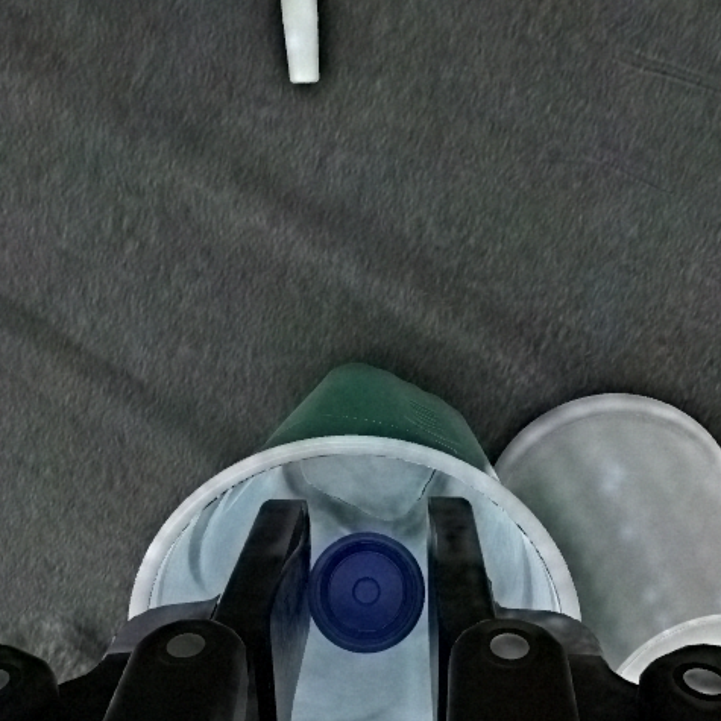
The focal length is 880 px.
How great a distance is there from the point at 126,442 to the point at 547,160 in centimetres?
17.2

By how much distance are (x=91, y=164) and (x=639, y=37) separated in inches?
6.98

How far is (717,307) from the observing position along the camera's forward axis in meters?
0.29

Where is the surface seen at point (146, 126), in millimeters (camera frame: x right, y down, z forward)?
(-67, -74, 283)

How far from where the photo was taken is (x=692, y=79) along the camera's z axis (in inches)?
10.73

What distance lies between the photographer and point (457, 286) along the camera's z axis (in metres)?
0.29

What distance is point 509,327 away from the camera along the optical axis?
297 mm

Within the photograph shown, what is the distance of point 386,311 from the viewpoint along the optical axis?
0.29 metres

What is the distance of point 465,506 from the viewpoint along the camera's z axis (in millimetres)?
130

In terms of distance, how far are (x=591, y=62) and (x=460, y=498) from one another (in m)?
0.19

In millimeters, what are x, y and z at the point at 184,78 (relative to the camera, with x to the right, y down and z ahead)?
(-55, -89, 280)

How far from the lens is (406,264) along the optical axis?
0.957 feet

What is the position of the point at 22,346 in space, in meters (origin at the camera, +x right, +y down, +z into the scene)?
(-0.114, -0.005, 0.305)

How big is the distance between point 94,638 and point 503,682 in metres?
0.28

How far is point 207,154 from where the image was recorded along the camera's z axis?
0.28 metres

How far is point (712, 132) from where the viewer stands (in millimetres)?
276

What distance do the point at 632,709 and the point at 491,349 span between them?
0.700 ft
